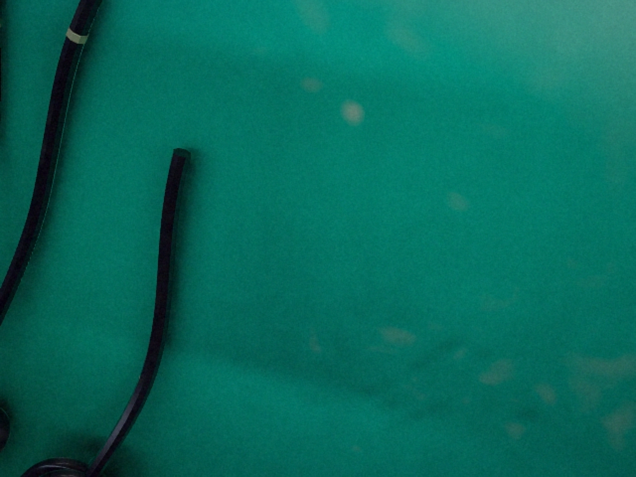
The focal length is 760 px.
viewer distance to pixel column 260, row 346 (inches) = 7
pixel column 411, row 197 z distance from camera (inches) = 6
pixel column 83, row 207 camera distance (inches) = 7
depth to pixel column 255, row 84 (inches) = 6
